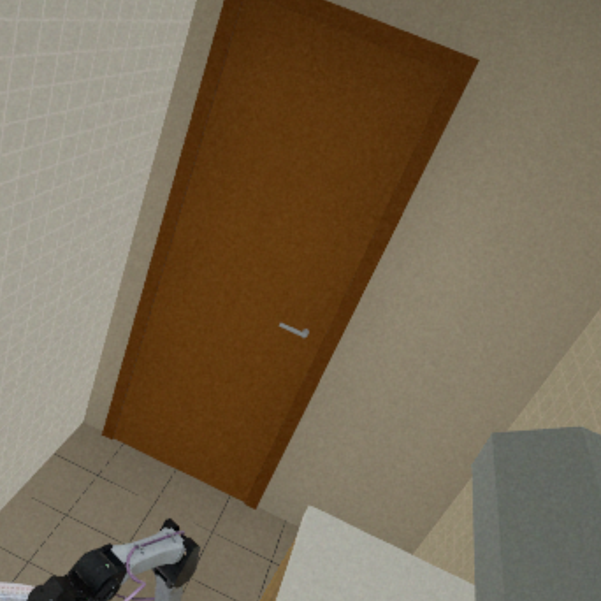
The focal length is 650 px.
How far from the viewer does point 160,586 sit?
1.336 m

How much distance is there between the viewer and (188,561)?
49.86 inches

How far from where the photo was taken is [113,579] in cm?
107.2

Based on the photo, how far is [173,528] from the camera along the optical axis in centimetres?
128.1

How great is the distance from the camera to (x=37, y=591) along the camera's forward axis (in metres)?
0.997

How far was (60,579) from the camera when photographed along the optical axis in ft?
3.342

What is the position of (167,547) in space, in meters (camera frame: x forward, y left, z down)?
(1.220, 0.260, 0.490)

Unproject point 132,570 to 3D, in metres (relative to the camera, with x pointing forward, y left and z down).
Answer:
(1.129, 0.308, 0.501)

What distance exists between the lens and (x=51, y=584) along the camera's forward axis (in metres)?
0.998

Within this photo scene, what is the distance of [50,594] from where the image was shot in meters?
0.990

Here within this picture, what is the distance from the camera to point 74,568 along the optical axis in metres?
1.085
